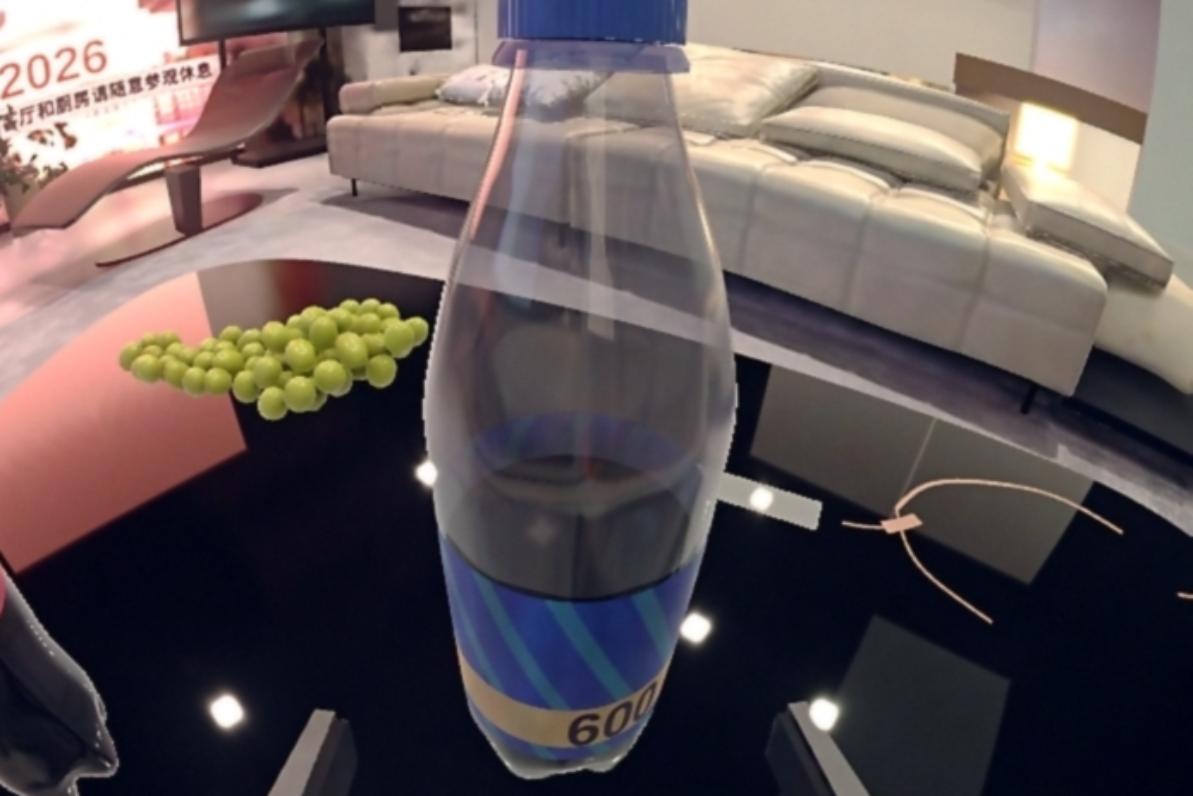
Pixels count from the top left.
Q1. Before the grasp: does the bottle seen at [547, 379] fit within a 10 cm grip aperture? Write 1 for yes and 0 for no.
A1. 1

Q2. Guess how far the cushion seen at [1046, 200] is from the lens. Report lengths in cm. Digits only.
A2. 93.8

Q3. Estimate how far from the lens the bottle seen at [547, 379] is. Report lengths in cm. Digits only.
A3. 8.8

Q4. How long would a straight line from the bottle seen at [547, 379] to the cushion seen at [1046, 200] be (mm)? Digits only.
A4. 1484

